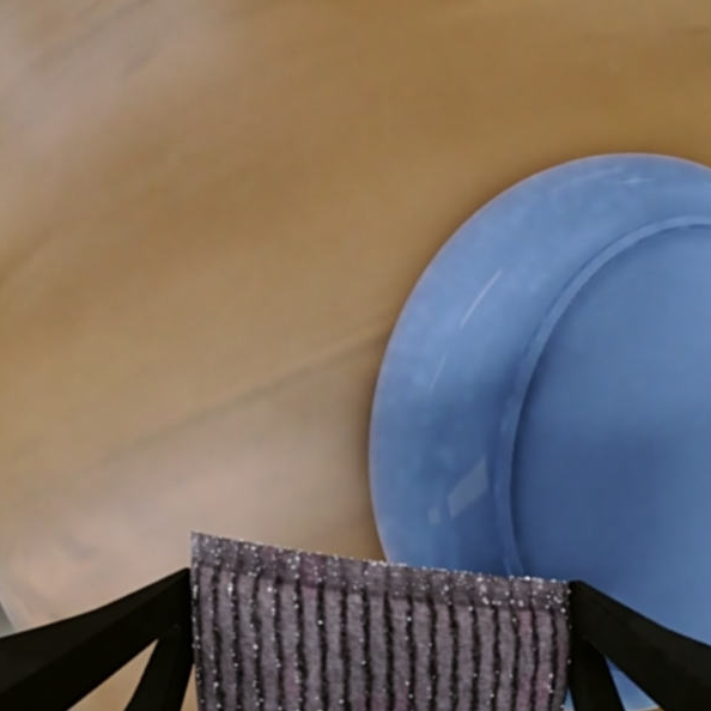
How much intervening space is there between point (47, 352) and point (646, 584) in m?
0.262

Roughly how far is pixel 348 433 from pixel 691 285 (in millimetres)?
133

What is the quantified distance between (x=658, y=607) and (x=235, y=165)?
9.29 inches

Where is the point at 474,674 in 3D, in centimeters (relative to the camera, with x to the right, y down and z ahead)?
(2.4, 6.7, 7.8)

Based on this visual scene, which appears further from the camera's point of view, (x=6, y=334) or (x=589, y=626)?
(x=6, y=334)

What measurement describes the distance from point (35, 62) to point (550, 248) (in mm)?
303

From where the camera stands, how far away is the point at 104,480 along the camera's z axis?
0.177 meters

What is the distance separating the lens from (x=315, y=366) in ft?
0.561

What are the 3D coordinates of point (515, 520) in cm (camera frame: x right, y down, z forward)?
(4.7, 4.9, 12.6)

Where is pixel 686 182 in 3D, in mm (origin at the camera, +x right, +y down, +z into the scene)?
(117, -65, 128)

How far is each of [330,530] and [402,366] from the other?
2.78 inches

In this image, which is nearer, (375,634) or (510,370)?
(375,634)

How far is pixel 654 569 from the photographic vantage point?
0.396ft

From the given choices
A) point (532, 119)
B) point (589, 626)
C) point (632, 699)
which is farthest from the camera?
point (532, 119)

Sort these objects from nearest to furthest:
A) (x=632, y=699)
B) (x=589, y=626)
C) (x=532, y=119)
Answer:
(x=589, y=626) → (x=632, y=699) → (x=532, y=119)

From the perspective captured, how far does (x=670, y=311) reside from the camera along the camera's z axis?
12.5 cm

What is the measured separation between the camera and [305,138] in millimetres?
176

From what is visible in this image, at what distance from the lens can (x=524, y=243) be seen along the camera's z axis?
5.27 inches

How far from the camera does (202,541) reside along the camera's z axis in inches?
3.80

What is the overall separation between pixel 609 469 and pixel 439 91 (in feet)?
0.530

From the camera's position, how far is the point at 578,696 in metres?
0.073

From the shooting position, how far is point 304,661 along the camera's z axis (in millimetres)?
81

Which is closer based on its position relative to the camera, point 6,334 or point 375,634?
point 375,634
